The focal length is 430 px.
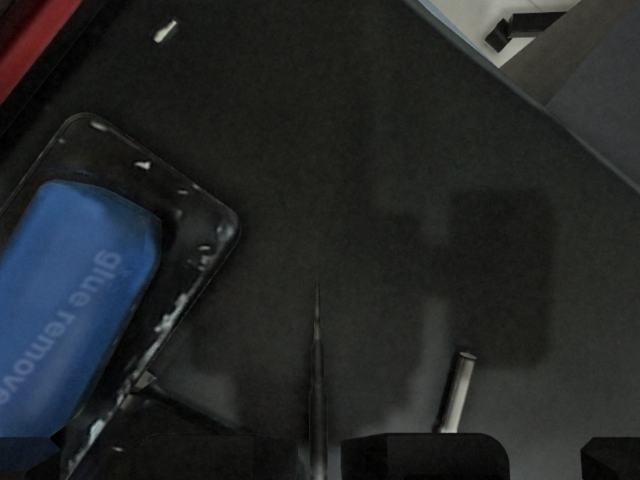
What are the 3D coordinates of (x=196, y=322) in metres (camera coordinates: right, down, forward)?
(-0.050, 0.033, 0.171)

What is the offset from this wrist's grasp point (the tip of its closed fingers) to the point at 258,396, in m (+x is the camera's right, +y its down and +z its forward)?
(-0.025, -0.019, 0.006)

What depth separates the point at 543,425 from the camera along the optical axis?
17.4cm

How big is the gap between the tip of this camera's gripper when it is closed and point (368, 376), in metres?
0.04

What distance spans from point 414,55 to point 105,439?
0.19m

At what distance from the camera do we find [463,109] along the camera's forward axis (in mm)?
166

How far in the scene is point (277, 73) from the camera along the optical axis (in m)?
0.17

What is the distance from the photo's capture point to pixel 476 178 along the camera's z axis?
0.17m

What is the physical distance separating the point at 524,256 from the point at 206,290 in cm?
12.8

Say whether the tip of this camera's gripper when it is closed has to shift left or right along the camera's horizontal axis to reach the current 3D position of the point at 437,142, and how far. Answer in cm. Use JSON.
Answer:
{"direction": "right", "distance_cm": 4.6}

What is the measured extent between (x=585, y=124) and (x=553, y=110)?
0.01m

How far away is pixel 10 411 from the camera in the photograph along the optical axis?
0.13m

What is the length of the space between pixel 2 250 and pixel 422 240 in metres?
0.15

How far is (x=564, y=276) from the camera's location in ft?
0.56

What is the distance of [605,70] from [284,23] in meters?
0.13

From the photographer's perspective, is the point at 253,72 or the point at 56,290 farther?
the point at 253,72

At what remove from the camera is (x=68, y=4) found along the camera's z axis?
14.3cm

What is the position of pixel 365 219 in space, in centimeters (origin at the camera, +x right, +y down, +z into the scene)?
(1.8, -0.8, 16.9)

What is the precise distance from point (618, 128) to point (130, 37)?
19.5 cm

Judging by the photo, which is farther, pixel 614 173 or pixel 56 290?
pixel 614 173

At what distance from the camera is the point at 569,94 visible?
0.551ft

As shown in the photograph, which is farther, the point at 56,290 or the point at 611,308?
the point at 611,308

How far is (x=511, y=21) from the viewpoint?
80.5 cm

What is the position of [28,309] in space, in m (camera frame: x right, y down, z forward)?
(-0.092, 0.022, 0.133)
